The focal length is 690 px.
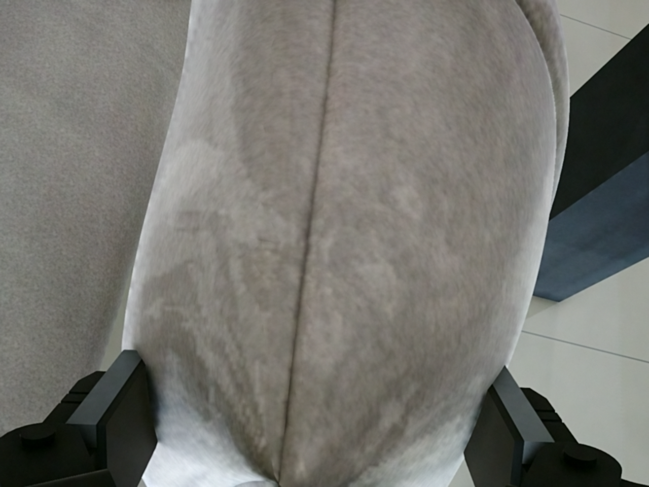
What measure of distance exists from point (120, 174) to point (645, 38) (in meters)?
0.509

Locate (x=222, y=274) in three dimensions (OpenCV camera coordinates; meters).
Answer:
(-0.014, 0.004, 0.097)

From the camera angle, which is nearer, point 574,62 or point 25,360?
point 25,360

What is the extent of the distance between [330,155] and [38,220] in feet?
1.188

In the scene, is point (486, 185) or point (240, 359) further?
point (486, 185)

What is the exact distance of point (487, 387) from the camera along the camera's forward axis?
0.130m

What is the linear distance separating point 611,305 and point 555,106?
2.901 feet

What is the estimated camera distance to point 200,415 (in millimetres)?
107

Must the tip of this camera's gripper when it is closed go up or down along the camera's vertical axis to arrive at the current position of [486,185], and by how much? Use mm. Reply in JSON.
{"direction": "up", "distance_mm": 43}

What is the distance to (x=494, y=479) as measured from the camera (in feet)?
0.406

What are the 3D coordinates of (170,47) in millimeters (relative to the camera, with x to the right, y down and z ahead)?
(-116, -147, 522)

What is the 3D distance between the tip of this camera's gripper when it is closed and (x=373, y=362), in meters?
0.066

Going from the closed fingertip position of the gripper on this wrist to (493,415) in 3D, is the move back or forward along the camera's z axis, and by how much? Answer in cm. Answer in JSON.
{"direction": "back", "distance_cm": 2.4}

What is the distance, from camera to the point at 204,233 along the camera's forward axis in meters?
0.106

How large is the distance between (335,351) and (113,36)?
0.452 meters

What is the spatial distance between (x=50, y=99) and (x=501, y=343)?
39.3 centimetres

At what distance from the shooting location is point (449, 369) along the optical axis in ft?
0.341

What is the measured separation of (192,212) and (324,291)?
0.114ft

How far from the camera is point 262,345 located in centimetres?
8.4

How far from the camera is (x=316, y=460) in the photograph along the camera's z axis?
0.078 m

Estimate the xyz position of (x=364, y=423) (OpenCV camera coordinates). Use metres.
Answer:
(0.005, 0.022, 0.086)

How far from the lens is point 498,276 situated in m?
0.118

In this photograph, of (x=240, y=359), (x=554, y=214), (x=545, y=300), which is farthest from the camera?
(x=545, y=300)

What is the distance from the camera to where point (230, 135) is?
0.112 metres

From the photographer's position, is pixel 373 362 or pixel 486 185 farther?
pixel 486 185

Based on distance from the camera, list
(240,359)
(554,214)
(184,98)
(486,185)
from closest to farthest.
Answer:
(240,359)
(486,185)
(184,98)
(554,214)

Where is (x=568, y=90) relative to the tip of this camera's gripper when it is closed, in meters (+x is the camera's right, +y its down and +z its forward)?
(0.066, -0.074, 0.031)
